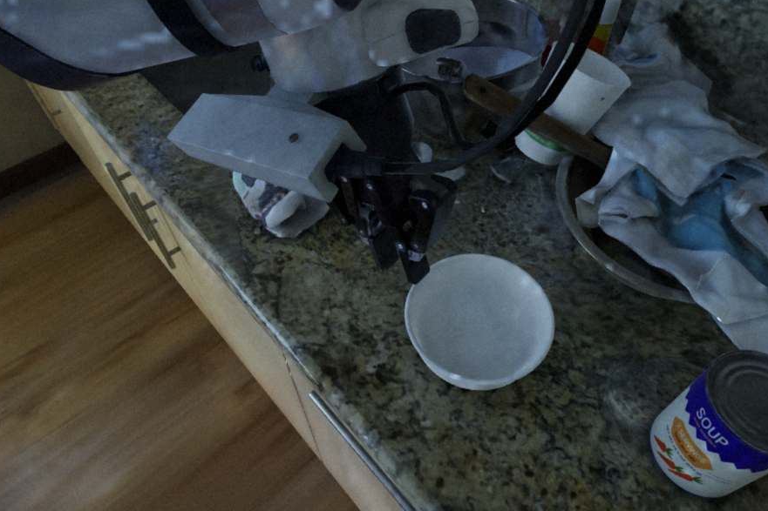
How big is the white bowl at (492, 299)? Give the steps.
True span ≈ 12.6 cm
Edge pixels: (448, 257), (511, 383)
Span in pixels = √((511 − 448)² + (383 − 257)²) = 141 px
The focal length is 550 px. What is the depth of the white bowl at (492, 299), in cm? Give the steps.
Distance = focal length × true span / span in pixels = 550 × 12.6 / 141 = 49.1 cm
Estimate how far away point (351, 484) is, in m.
0.970
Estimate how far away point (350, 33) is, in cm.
29.8
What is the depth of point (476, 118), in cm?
60.2
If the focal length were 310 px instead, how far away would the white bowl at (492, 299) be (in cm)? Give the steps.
Distance = focal length × true span / span in pixels = 310 × 12.6 / 141 = 27.7 cm
